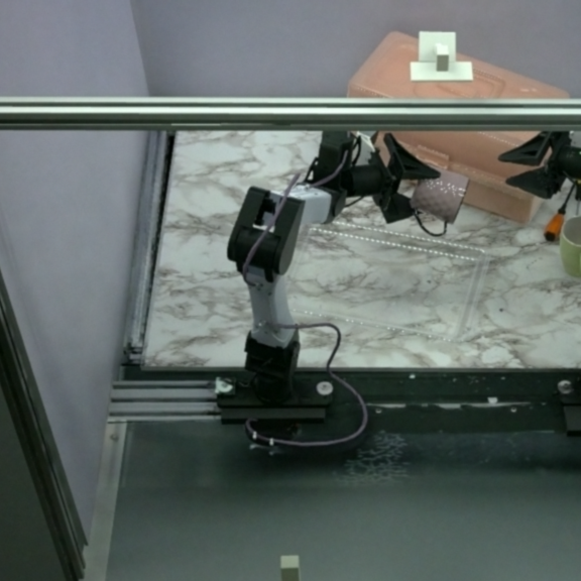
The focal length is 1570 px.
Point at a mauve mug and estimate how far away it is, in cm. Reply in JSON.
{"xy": [451, 190], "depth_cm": 281.1}
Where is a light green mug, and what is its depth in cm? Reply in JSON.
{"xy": [574, 233], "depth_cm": 303.3}
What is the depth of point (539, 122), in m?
1.953
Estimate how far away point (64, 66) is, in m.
2.503
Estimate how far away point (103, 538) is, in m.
2.592
